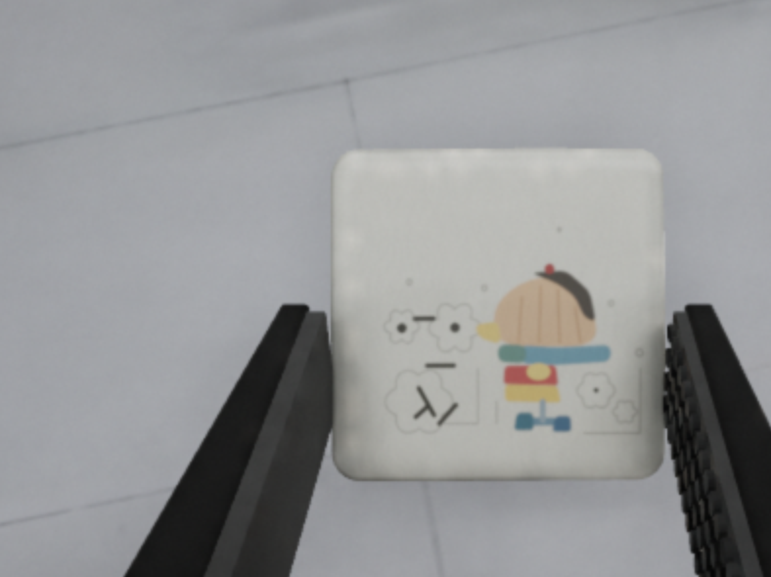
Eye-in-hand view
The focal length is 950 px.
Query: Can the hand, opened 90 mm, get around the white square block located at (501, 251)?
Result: Yes.
